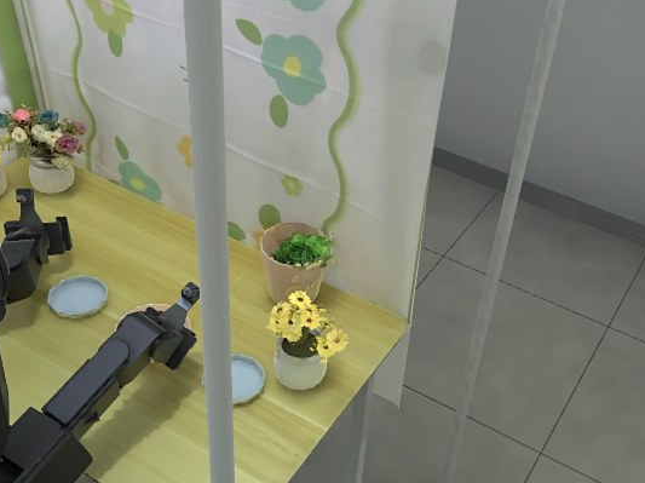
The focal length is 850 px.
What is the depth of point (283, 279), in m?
1.589
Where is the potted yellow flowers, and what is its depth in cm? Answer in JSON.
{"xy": [293, 363], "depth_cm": 145.9}
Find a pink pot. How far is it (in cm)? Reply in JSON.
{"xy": [288, 256], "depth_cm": 162.1}
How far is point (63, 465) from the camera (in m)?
1.206
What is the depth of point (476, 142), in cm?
326.5
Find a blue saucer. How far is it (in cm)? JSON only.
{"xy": [76, 298], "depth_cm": 162.7}
